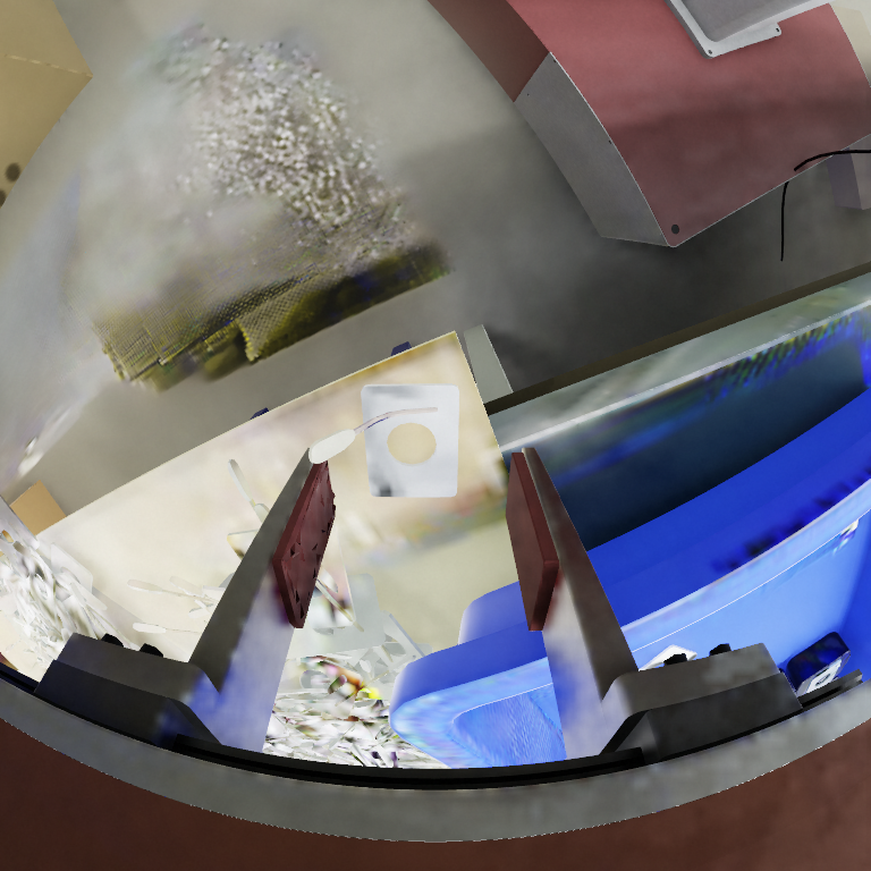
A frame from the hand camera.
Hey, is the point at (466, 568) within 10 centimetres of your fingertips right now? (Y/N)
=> Y
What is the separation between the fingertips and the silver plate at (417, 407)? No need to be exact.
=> 1 inch
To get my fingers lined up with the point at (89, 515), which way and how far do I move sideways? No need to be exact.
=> 6 inches to the left
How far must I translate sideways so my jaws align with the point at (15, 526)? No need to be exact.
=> 9 inches to the left
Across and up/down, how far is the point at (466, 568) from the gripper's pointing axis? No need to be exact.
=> 1 inch to the right / 2 inches down
